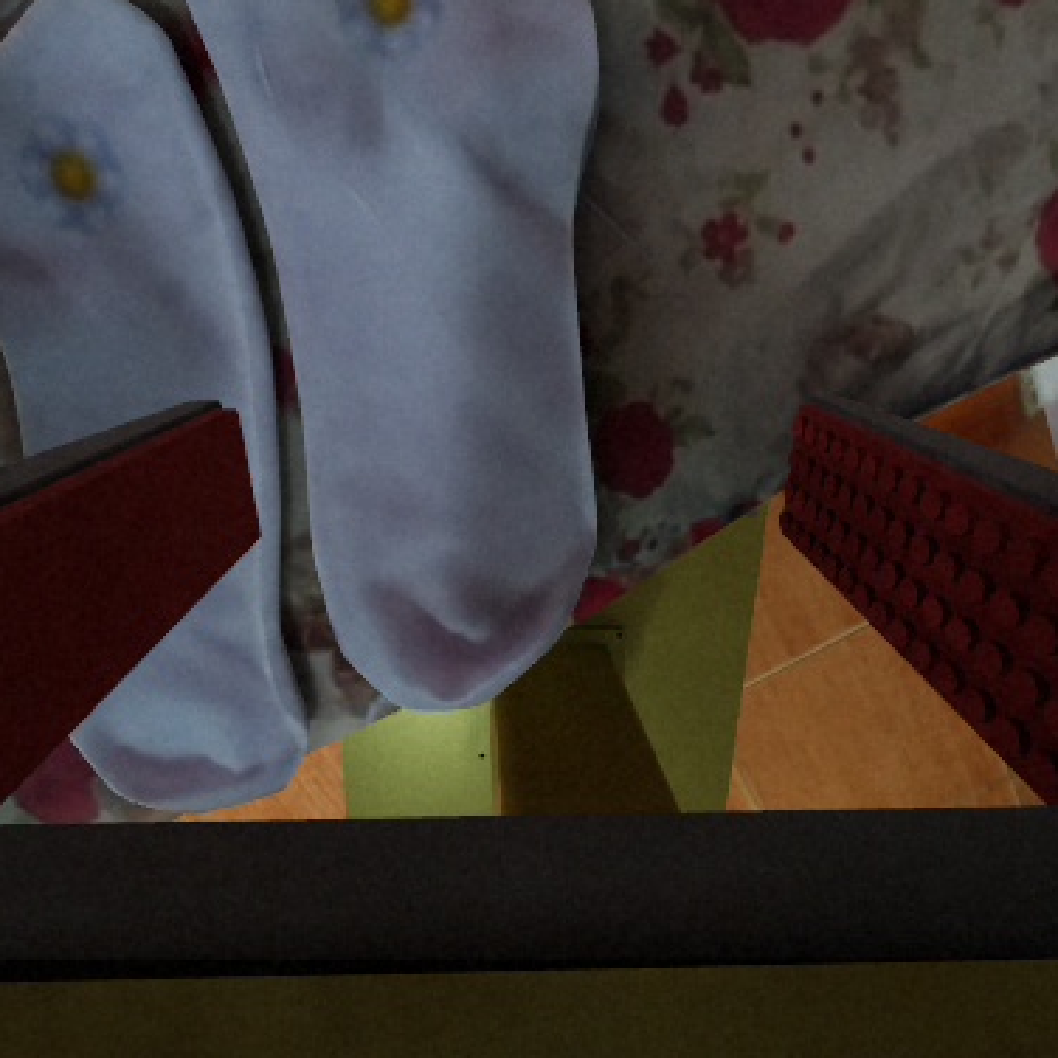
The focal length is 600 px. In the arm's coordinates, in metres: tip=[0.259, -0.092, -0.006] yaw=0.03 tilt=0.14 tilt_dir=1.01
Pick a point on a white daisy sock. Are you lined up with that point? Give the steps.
White daisy sock: pixel (398, 108)
Where the gripper would land: (500, 403)
Gap right in the picture: about -0.027 m
Gap up in the picture: about 0.081 m
Picture right, in the arm's axes = (cos(yaw), sin(yaw)) = (cos(0.03), sin(0.03)) = (1.000, 0.030)
Picture up, in the arm's axes = (-sin(yaw), cos(yaw)) = (-0.030, 1.000)
Move = gap right * picture right + gap up * picture up = -0.027 * (1.000, 0.030) + 0.081 * (-0.030, 1.000) = (-0.029, 0.080) m
Goal = tip + move = (0.259, -0.092) + (-0.029, 0.080) = (0.230, -0.012) m
Length of the move = sqrt((-0.029)^2 + 0.080^2) = 0.085 m
Lined up (within 0.02 m)? 0.085 >= 0.02, so no
